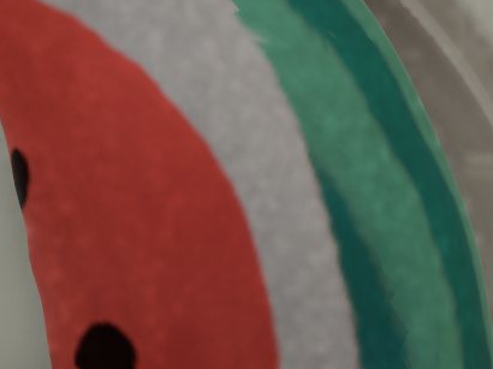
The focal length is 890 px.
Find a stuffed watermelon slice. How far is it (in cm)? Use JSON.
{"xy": [235, 185], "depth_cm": 8.2}
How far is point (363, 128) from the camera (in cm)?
8.6
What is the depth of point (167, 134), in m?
0.083
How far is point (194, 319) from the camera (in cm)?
8.4
